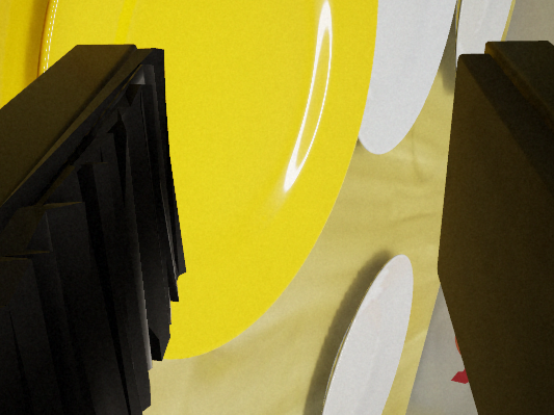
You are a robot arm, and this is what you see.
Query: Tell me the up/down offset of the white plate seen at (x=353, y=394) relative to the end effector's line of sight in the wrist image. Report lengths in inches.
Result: Down by 10.5 inches
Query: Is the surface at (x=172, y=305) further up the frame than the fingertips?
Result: No
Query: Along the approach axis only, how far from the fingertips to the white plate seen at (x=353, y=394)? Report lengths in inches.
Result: Approx. 10.2 inches
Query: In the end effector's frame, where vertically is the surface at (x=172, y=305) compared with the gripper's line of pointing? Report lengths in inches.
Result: Down by 2.8 inches
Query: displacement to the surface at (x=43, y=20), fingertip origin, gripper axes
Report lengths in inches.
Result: Left by 1.8 inches, then up by 0.2 inches, then forward by 1.9 inches
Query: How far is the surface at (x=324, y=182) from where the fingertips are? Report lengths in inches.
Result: Approx. 6.2 inches
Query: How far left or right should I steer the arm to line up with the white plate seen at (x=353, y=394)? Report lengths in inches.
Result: Right by 1.3 inches
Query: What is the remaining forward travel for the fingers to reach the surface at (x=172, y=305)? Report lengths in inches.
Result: Approx. 2.8 inches
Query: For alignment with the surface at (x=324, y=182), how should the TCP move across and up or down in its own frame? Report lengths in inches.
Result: Right by 0.3 inches, then down by 2.7 inches
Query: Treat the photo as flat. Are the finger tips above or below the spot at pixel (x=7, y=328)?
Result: Above
